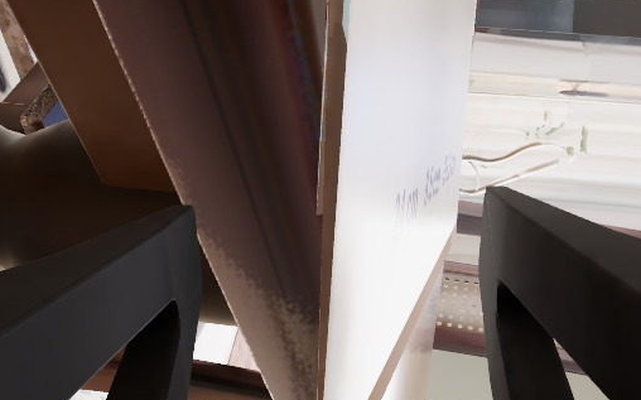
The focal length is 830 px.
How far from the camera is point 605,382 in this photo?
6.3cm

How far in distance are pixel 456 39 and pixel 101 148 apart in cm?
14.9

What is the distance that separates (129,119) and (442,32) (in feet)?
0.471

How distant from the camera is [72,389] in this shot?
0.072 metres

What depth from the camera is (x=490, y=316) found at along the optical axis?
106mm

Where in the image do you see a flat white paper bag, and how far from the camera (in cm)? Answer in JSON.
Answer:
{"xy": [393, 20], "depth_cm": 12.6}

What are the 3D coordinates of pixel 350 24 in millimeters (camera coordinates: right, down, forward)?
(3, -20, 97)

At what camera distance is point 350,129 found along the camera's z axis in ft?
0.332

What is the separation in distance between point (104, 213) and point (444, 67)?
0.585 ft

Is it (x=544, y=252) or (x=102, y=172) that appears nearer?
(x=544, y=252)

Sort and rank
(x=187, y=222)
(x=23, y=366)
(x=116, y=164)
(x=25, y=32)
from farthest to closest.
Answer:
(x=116, y=164) > (x=25, y=32) > (x=187, y=222) > (x=23, y=366)

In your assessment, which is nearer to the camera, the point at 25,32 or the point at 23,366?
the point at 23,366

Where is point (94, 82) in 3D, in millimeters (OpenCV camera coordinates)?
(-79, -41, 294)

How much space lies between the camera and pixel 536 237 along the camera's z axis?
81 mm

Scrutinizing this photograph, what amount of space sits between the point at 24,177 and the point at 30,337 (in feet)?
1.021

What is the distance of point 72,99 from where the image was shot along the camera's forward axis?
30.4 centimetres

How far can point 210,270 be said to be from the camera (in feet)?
1.106

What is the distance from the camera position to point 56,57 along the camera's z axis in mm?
287
